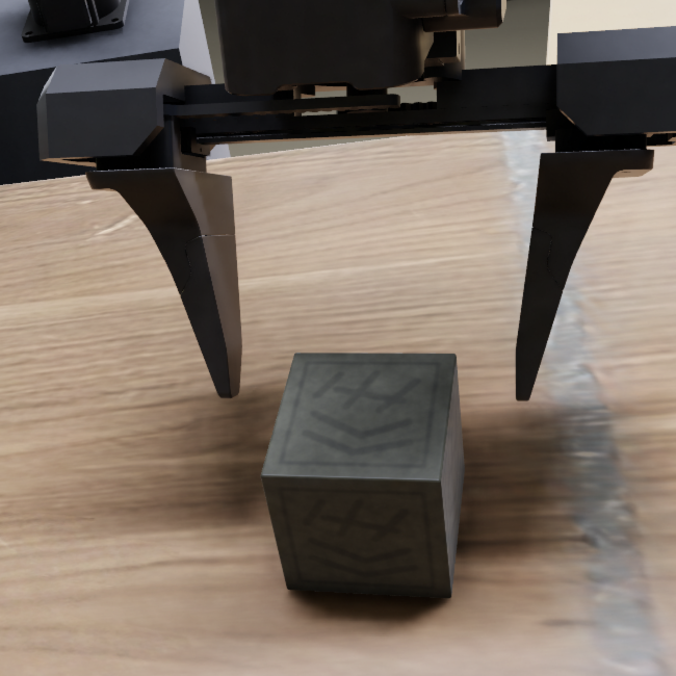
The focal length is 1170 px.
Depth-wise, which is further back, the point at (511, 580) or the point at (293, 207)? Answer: The point at (293, 207).
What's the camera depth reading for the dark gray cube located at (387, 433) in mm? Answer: 343 mm.
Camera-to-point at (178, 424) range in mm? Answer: 436 mm.
